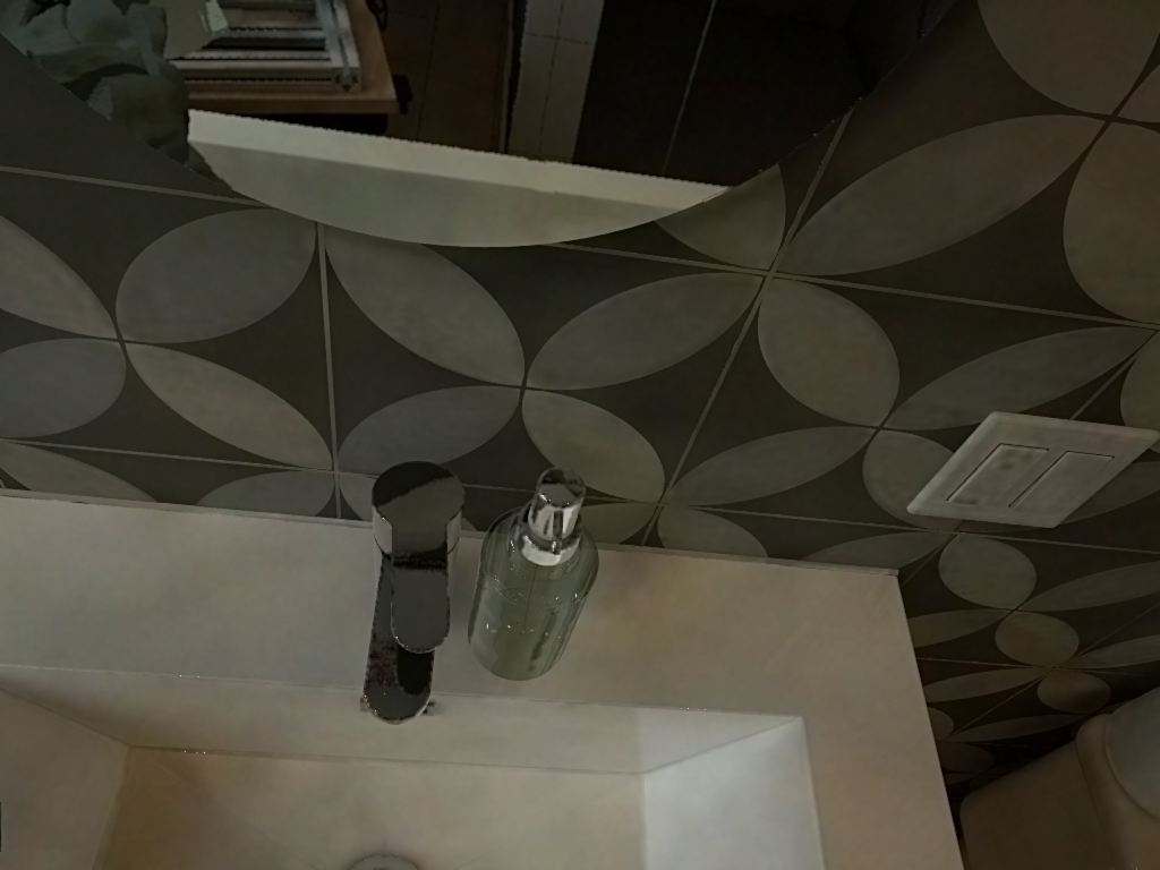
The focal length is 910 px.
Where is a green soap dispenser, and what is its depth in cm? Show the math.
Location: (543, 570)
Edge pixels: (481, 549), (587, 596)
Apparent size = √((587 − 481)² + (596 − 549)²) = 116 px
Actual size ≈ 6.8 cm
Distance from the camera = focal length × actual size / apparent size = 910 × 6.8 / 116 = 53.3 cm
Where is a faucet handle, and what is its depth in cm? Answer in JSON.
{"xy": [415, 492], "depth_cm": 50.8}
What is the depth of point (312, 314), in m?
0.48
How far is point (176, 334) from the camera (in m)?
0.49
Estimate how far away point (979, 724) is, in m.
1.00
